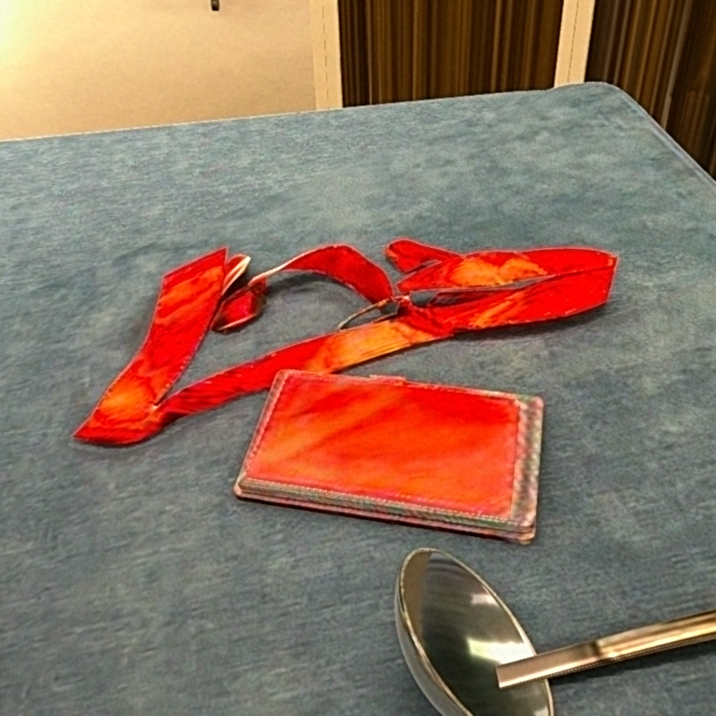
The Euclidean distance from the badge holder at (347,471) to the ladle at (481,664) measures 10.2 centimetres.
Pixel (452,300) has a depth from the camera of 47.4 centimetres.
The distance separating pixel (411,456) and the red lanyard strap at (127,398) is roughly 14.6 centimetres.
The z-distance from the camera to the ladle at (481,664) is 29.8 centimetres.
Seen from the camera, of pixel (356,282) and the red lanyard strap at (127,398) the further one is pixel (356,282).
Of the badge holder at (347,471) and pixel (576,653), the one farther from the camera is the badge holder at (347,471).
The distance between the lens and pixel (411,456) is 37.1 centimetres.
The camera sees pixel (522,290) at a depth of 46.1 centimetres.
